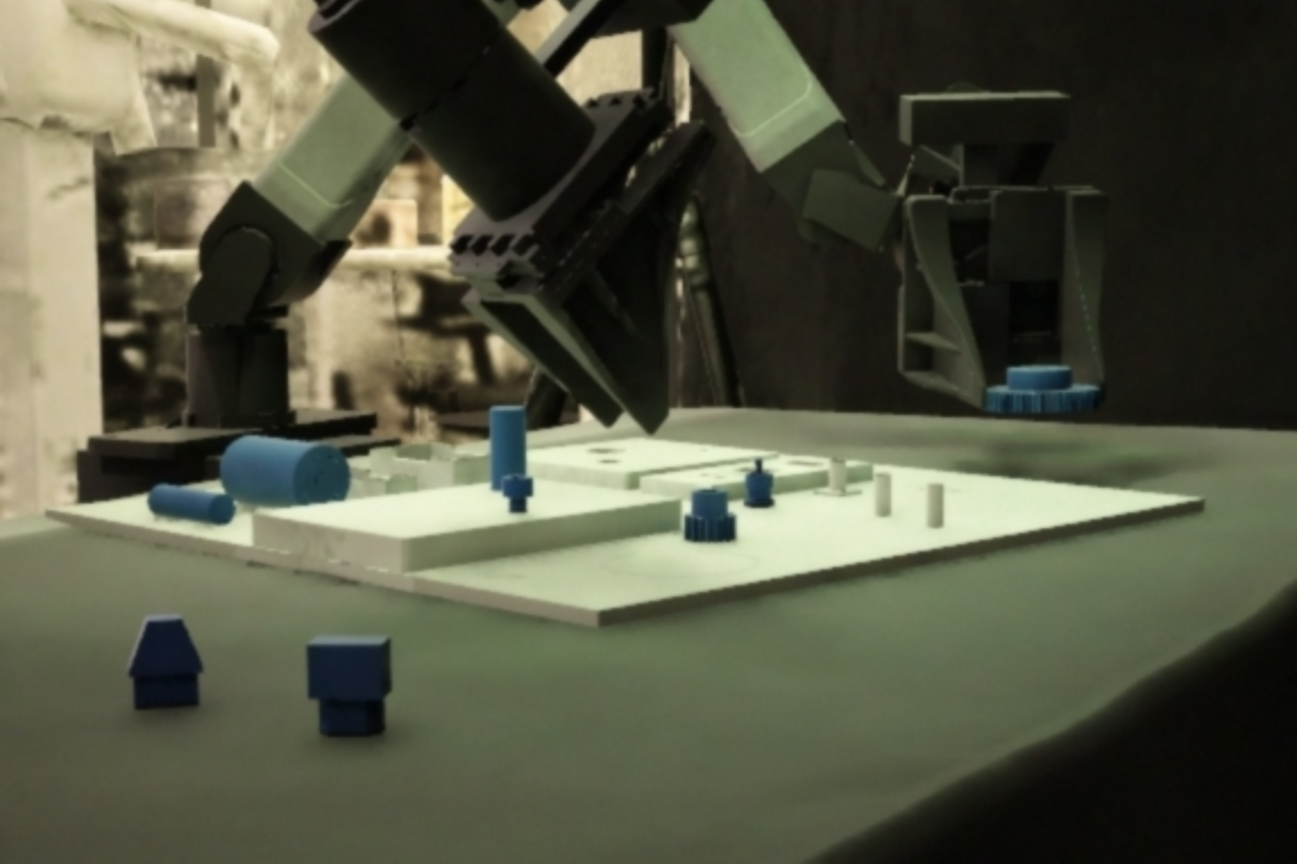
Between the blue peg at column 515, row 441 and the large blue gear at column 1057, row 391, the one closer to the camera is the blue peg.
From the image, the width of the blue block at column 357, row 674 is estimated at twenty-three millimetres.
